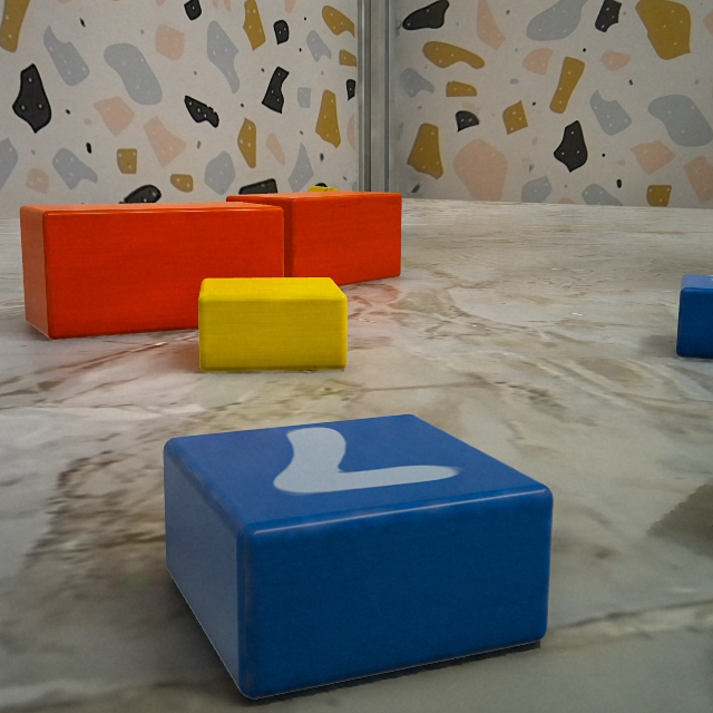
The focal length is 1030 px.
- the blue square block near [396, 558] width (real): 3.6 cm
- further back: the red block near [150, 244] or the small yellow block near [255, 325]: The red block
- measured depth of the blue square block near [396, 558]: 8.2 cm
